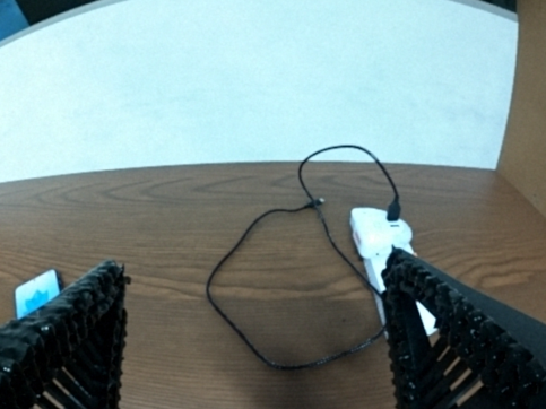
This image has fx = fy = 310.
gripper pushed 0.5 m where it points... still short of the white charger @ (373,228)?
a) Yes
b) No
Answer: b
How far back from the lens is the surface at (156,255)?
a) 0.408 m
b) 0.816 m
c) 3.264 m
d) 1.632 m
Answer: a
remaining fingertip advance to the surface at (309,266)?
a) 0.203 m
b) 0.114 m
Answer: a
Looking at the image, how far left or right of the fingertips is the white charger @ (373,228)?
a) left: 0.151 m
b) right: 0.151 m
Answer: b
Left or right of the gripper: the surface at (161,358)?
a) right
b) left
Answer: b
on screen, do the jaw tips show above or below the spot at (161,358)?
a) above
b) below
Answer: a
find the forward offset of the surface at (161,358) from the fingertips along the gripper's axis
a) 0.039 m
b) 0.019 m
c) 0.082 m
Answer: c
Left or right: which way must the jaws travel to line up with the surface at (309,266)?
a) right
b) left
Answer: a
